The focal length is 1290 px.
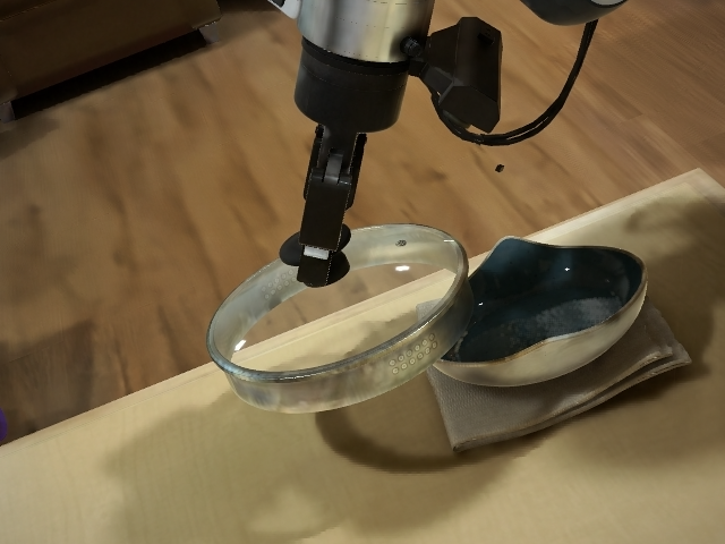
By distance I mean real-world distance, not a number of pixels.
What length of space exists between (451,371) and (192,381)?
0.274 metres

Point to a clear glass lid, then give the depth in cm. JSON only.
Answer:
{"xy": [393, 332], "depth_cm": 88.8}

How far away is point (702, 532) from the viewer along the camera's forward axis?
2.739ft

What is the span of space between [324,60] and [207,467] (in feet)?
1.188

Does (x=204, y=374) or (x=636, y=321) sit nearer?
(x=636, y=321)

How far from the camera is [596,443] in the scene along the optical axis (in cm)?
92.9

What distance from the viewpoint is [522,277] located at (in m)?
1.085

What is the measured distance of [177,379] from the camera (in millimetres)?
1143

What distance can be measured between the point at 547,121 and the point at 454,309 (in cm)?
19.3

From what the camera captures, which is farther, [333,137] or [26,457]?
[26,457]

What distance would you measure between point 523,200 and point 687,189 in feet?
5.122

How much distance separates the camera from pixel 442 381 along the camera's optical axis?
40.11 inches

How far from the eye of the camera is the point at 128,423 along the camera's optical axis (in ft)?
3.638

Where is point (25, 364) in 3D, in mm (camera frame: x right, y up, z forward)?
(-713, -195, 2735)

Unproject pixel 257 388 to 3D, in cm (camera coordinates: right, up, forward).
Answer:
(-7.4, -8.2, 91.6)

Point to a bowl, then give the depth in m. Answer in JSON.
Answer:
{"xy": [528, 341], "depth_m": 1.002}

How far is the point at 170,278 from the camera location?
2.865 meters

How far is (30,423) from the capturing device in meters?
2.549

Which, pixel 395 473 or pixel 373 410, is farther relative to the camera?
pixel 373 410
